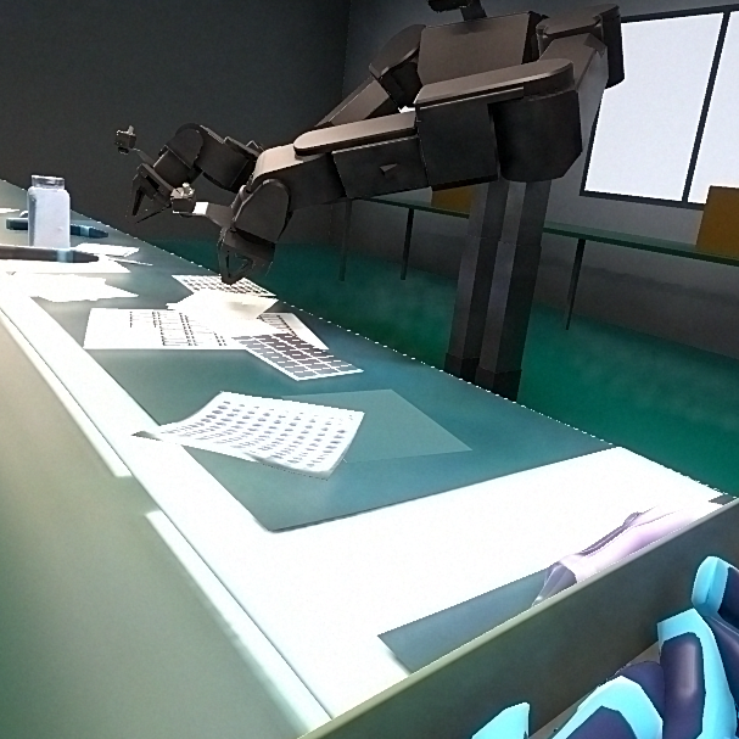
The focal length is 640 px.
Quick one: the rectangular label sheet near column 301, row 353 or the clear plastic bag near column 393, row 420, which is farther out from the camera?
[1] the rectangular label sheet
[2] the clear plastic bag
[1] the rectangular label sheet
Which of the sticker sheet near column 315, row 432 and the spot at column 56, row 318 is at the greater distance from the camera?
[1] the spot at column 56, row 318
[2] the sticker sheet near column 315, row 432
[1] the spot at column 56, row 318
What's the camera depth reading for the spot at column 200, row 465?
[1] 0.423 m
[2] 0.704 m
[1] 0.423 m
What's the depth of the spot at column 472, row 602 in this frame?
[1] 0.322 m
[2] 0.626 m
[1] 0.322 m
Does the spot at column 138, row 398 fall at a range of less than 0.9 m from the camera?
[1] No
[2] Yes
[2] Yes
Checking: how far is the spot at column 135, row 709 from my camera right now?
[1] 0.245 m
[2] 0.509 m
[1] 0.245 m
